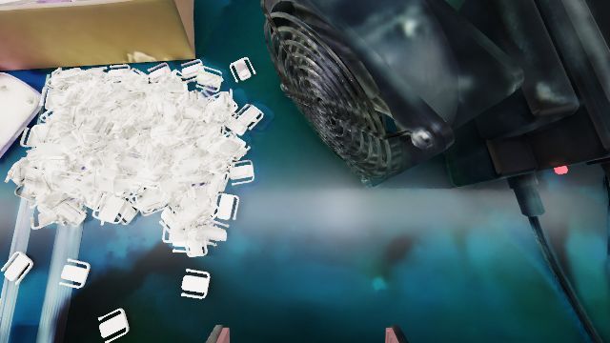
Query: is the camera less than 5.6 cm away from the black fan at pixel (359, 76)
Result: No
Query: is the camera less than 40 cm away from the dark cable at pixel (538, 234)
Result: Yes
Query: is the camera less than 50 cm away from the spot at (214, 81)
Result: Yes
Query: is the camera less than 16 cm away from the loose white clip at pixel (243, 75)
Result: No
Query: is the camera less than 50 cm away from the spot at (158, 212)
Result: Yes
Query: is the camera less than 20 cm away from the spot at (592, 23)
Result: Yes
